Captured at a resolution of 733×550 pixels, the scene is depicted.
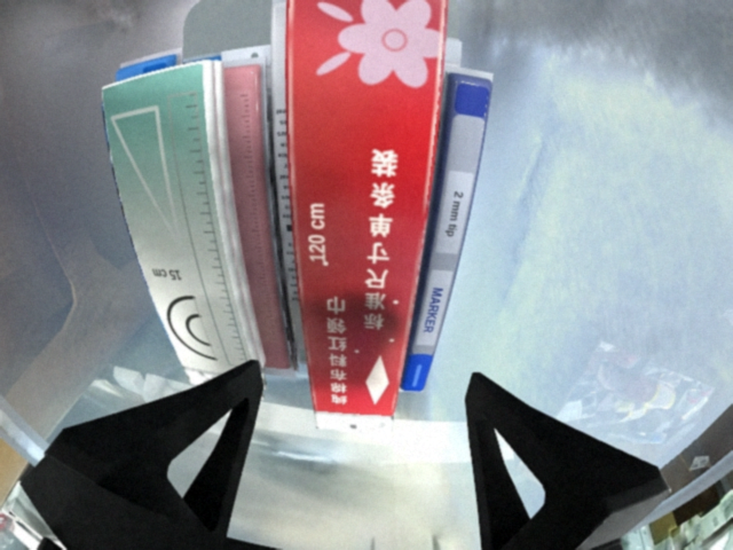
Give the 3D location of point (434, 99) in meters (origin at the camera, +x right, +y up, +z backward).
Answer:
(0.026, 0.067, -0.109)

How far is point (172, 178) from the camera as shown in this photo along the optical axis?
0.127m

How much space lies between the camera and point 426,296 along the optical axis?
0.595ft

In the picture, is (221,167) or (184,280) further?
(184,280)

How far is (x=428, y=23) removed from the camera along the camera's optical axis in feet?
0.302

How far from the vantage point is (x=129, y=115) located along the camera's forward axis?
10.9 centimetres

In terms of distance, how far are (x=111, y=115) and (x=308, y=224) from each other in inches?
4.56

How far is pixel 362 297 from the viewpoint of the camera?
6.42 inches

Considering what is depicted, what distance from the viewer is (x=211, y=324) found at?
17.8 centimetres

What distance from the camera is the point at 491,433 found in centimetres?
9.4

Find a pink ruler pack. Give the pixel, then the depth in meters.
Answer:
(269, 303), 0.190 meters

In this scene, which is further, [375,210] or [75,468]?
[375,210]

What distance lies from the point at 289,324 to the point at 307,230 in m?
0.097

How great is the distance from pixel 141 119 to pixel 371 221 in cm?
11.9

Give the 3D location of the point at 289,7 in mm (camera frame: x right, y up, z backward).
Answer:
(-29, 100, -89)

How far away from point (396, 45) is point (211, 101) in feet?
0.257

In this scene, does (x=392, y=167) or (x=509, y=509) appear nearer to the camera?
(x=509, y=509)

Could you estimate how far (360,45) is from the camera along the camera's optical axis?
0.098 metres
